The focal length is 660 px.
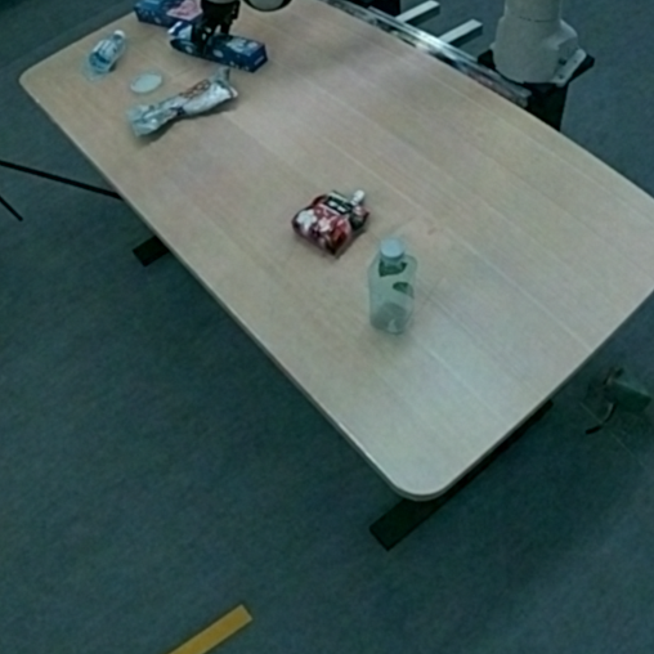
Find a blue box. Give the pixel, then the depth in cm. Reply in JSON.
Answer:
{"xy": [251, 53], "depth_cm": 129.0}

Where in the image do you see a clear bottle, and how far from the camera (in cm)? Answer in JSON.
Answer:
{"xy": [385, 309], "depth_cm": 89.1}

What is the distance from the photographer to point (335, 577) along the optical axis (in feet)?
4.663

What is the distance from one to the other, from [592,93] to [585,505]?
161.2cm

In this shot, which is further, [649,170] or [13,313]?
[649,170]

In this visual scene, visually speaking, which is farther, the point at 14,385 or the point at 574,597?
the point at 14,385

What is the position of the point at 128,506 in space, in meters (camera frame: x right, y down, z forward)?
(-0.488, 0.449, 1.540)

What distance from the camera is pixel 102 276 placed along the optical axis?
6.443 ft

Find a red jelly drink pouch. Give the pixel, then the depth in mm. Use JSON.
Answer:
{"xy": [323, 220], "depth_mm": 1020}

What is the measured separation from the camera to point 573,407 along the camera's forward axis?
1616 millimetres

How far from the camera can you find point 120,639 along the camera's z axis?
135.2 centimetres

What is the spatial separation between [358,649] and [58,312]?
1.309m

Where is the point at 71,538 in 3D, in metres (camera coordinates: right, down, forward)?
(-0.629, 0.532, 1.495)

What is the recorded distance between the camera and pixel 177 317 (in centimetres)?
185.3

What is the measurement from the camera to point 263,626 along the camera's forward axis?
1364 millimetres

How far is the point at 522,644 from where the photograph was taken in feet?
4.282

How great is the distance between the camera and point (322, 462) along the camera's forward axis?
5.187ft

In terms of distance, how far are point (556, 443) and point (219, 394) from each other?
878mm

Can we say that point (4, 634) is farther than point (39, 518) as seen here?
No

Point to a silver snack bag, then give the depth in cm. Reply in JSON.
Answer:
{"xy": [206, 97], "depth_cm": 122.7}

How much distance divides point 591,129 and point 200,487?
1804 millimetres
